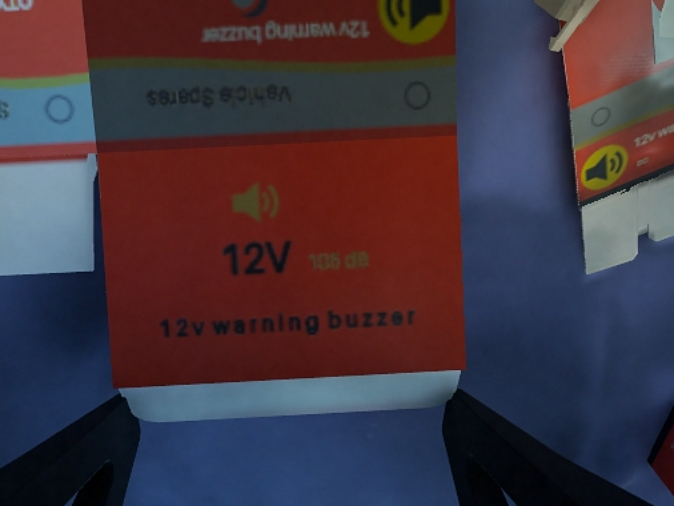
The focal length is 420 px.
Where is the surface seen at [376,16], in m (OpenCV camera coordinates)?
(0.008, -0.050, 0.089)

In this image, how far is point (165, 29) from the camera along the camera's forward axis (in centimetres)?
8.6

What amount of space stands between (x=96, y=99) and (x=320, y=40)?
5.0cm

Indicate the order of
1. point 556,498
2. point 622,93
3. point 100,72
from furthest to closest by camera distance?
1. point 622,93
2. point 100,72
3. point 556,498

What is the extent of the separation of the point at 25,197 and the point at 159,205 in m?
0.030

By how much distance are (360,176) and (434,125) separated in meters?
0.020

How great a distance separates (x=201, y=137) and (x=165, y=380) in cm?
5.4

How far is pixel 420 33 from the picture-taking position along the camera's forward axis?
0.090 meters

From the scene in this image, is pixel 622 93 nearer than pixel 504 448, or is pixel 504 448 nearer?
pixel 504 448

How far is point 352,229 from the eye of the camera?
0.093 m

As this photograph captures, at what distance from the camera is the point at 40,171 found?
8.8 cm

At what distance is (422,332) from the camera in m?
0.095

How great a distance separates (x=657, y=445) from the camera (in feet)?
0.796

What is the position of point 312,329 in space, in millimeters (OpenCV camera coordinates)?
(-6, 17, 93)

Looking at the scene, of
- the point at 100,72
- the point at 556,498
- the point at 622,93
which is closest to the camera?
the point at 556,498

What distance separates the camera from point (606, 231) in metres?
0.162

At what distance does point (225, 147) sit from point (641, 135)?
0.132 metres

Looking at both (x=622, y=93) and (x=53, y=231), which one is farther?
(x=622, y=93)

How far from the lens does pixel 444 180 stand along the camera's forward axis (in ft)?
0.308

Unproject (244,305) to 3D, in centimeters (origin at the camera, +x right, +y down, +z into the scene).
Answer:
(-2.1, 1.2, 9.2)

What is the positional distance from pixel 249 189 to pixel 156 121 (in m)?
0.025

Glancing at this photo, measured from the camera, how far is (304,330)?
0.306ft
